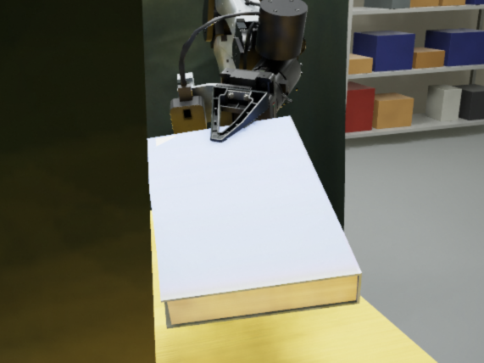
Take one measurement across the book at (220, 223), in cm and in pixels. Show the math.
Real span: about 16.0 cm
Edge pixels: (154, 232), (333, 208)
Span in the image = sqrt((333 - 154)^2 + (232 - 208)^2) = 181 px
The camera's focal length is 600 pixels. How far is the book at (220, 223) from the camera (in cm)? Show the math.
Depth = focal length * real span / span in the image = 600 * 16.0 / 181 = 53.0 cm
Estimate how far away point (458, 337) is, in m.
2.049
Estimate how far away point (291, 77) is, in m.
0.752
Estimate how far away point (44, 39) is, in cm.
25.2
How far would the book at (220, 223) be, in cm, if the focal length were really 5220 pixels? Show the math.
Depth = focal length * real span / span in the image = 5220 * 16.0 / 181 = 461.4 cm
